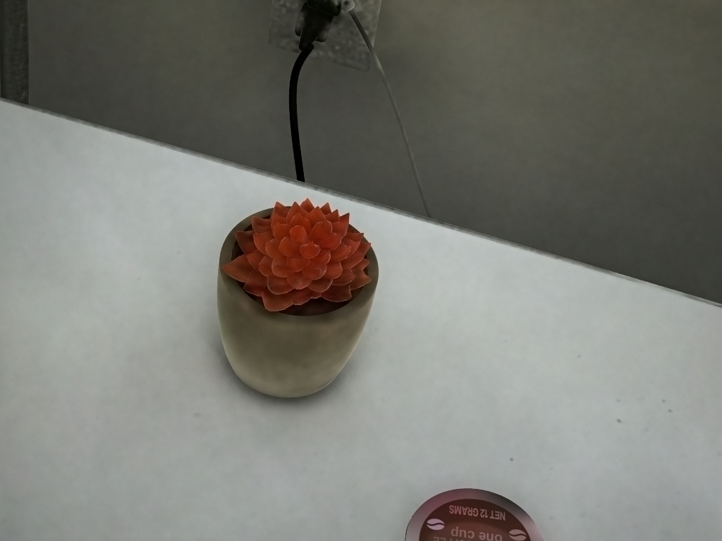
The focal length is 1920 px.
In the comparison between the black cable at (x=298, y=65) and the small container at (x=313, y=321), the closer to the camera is the small container.
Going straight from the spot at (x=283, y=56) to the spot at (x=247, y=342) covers 0.6m.
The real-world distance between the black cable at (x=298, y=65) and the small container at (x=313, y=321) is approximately 0.6m.
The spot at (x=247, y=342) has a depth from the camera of 0.7m.
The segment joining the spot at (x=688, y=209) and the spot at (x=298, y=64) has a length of 0.3m.
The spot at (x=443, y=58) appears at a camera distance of 1.3m.
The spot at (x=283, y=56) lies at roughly 1.3m from the camera.
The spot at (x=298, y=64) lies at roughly 1.3m from the camera.
